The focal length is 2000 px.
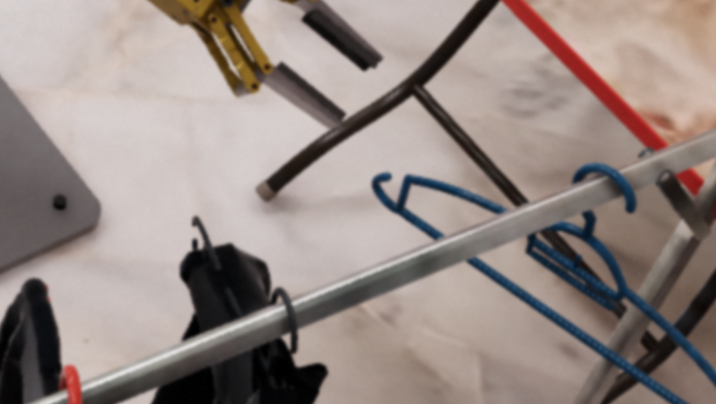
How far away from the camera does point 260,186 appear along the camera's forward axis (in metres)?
2.481

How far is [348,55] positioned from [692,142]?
0.280 metres

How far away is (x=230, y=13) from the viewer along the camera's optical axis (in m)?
1.519

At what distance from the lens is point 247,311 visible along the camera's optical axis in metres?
1.486

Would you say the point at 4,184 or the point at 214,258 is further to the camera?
the point at 4,184

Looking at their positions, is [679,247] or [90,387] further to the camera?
[679,247]

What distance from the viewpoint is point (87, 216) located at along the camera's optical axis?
241.4 cm

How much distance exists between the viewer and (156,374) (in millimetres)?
1318

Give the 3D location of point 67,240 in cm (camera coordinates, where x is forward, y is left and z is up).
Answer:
(240.0, 34.6, -4.6)

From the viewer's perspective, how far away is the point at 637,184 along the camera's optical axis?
1504mm

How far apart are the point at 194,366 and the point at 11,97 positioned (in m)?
1.242

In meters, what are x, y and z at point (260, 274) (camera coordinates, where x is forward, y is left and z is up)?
(1.590, 0.078, -0.057)

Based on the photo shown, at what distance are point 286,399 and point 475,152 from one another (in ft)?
3.463

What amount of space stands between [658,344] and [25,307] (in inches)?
39.03

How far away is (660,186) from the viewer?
5.012 ft

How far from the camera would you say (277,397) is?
4.601 feet

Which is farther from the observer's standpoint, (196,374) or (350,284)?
(196,374)
